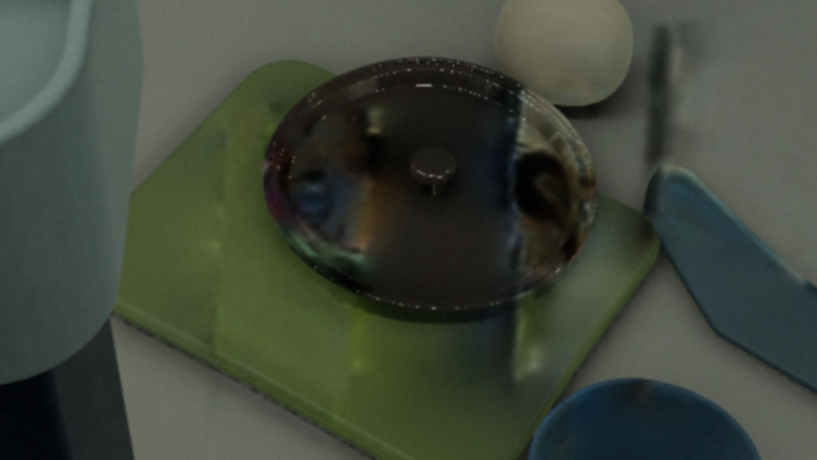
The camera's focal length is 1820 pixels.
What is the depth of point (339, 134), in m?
0.55
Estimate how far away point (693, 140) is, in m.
0.56
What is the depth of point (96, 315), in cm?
15.7
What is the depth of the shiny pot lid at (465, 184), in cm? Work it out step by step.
Physical span ~ 9.7 cm
Edge pixels: (264, 184), (596, 184)
Span in pixels = 596 - 264 = 332 px
Distance from the camera = focal length * physical span / span in pixels = 1820 * 9.7 / 332 = 53.2 cm
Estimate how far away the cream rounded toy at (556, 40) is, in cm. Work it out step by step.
Physical span ~ 4.1 cm
Edge pixels: (496, 31), (631, 53)
Span in pixels = sqrt((631 - 496)**2 + (53 - 31)**2) = 137 px
Distance from the camera = focal length * physical span / span in pixels = 1820 * 4.1 / 137 = 54.5 cm
